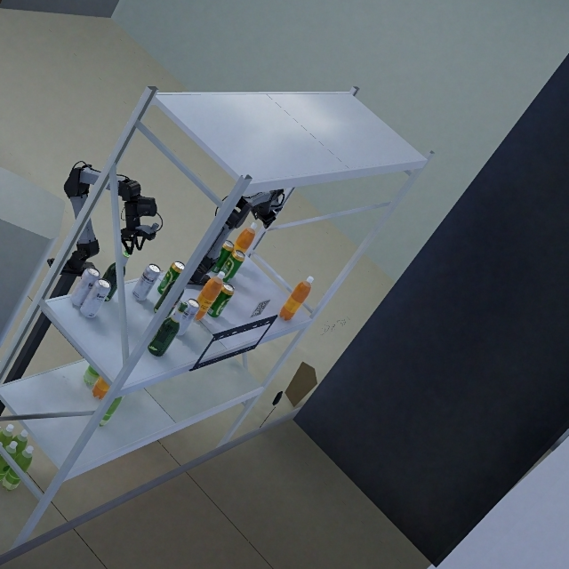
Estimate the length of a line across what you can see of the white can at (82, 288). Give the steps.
Physical size ≈ 16.7 cm
Edge pixels: (73, 303), (96, 268)
Apparent size = √((96 - 73)² + (303 - 268)²) = 42 px
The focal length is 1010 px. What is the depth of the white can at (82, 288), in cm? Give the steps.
Distance from the camera = focal length × physical size / apparent size = 1010 × 16.7 / 42 = 401.6 cm
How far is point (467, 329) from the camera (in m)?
5.266
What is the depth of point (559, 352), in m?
5.018
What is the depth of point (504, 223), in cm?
506.5
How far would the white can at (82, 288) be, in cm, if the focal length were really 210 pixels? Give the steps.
Distance from the camera = focal length × physical size / apparent size = 210 × 16.7 / 42 = 83.5 cm
